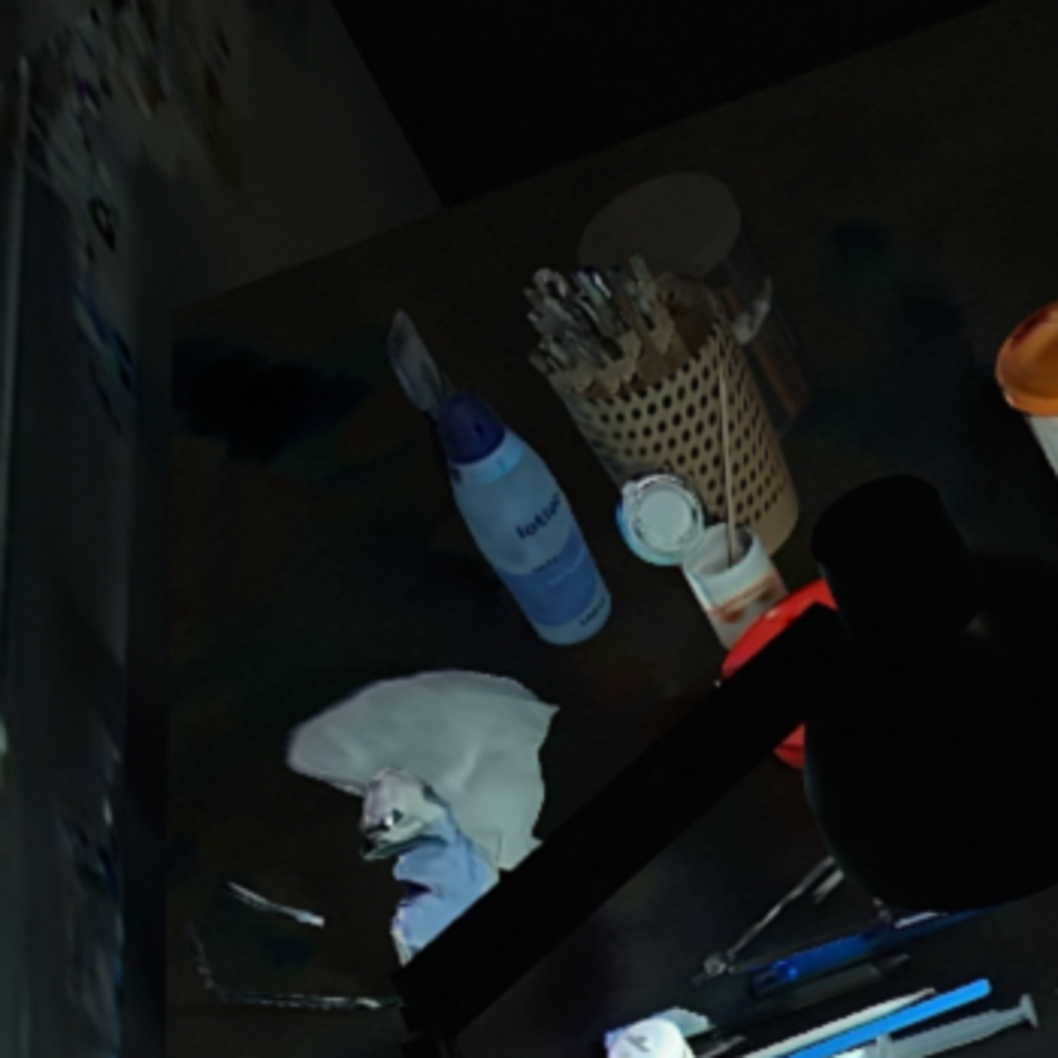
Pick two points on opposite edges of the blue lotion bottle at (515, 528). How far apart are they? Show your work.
Real span ≈ 4.7 cm
Edges: (481, 548), (566, 501)
Span in the image = √((566 - 481)² + (548 - 501)²) = 97 px
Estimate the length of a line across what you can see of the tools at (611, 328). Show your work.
Real span ≈ 6.4 cm
Edges: (541, 339), (670, 319)
Span in the image = √((670 - 541)² + (339 - 319)²) = 131 px
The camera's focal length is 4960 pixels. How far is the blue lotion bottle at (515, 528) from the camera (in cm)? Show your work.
Depth = focal length × real span / span in the image = 4960 × 4.7 / 97 = 240.3 cm
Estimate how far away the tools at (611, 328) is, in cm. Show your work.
Depth = focal length × real span / span in the image = 4960 × 6.4 / 131 = 242.3 cm
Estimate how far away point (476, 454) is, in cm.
237.5
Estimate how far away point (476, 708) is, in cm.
237.5
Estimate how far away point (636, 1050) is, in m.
2.087
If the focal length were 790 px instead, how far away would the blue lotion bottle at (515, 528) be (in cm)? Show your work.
Depth = focal length × real span / span in the image = 790 × 4.7 / 97 = 38.3 cm
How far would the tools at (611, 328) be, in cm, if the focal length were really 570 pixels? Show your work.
Depth = focal length × real span / span in the image = 570 × 6.4 / 131 = 27.8 cm
